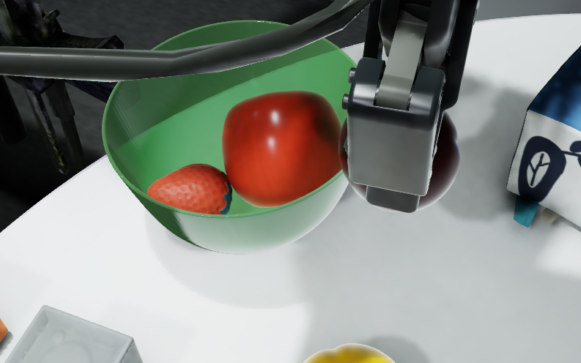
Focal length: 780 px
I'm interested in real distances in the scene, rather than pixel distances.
| distance between pixel (327, 1) and pixel (412, 257) | 139 cm |
| pixel (185, 58) depth from viewpoint | 15 cm |
| dist pixel (392, 274) to pixel (124, 292) | 16 cm |
| direct distance pixel (383, 265)–pixel (400, 193) | 16 cm |
| depth gap pixel (327, 1) vs pixel (412, 257) | 131 cm |
| pixel (124, 292) farther than pixel (400, 193) by | 15 cm |
